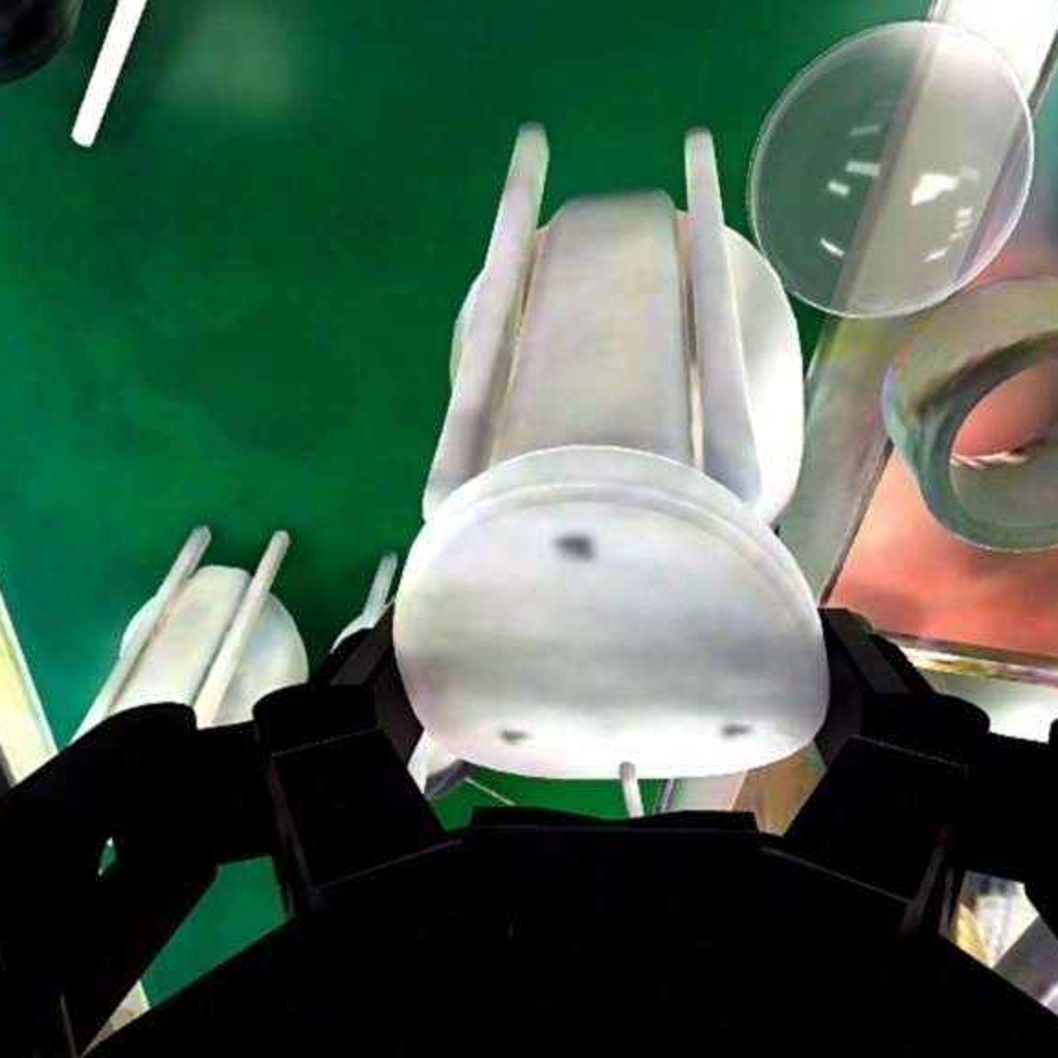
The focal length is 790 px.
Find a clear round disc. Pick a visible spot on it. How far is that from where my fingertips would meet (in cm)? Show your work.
Where the fingertips would meet: pixel (617, 651), depth ≈ 15.3 cm
Clear round disc: pixel (900, 232), depth ≈ 28.5 cm
Ahead = object depth - fingertip depth = 28.5 - 15.3 = 13.2 cm
Right of the fingertips ≈ 10.6 cm
Down from the fingertips ≈ -13.1 cm
Distance = sqrt(ahead^2 + right^2 + down^2) = sqrt(13.2^2 + 10.6^2 + (-13.1)^2) = 21.4 cm
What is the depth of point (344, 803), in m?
0.08
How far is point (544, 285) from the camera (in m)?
0.16
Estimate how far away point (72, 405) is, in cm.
39.6
